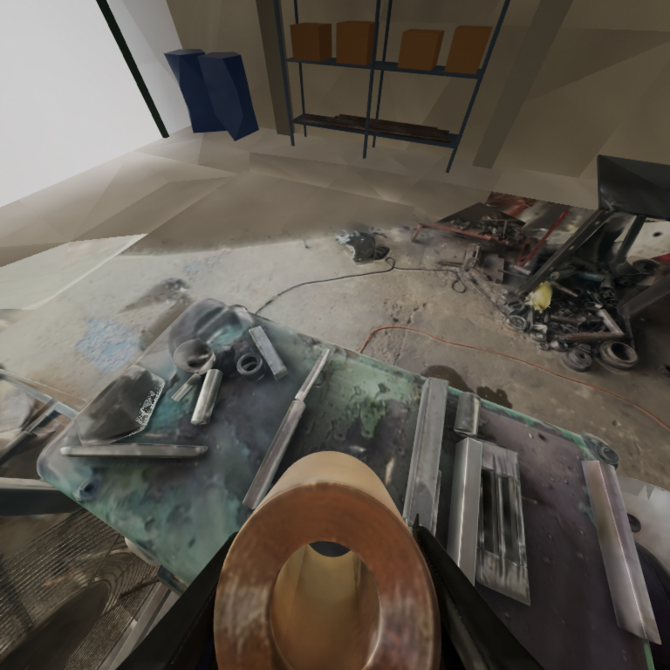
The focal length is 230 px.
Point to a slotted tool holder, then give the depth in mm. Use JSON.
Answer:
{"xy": [508, 540], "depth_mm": 130}

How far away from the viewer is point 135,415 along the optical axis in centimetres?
17.3

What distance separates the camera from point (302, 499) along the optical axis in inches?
2.47

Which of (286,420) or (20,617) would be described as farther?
(20,617)

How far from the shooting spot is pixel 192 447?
158mm

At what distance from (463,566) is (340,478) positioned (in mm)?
107

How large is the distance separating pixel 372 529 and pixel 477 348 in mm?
1838

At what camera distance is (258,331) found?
0.20 m

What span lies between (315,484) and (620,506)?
192 mm

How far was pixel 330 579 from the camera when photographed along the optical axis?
3.20 inches

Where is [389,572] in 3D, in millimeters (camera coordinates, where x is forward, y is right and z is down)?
(57, 13, 58)

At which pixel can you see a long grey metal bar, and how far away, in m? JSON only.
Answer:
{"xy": [425, 474], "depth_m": 0.139}

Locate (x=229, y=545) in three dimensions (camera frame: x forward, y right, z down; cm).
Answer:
(7.1, -3.2, 6.4)

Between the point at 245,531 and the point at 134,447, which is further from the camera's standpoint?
the point at 134,447

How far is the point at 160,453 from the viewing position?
0.508 feet

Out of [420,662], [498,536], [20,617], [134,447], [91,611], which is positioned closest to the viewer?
[420,662]

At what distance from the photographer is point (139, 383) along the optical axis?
184mm

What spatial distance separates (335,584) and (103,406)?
0.19 meters

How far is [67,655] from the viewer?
528mm

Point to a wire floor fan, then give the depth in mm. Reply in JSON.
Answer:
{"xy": [84, 604], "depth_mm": 525}
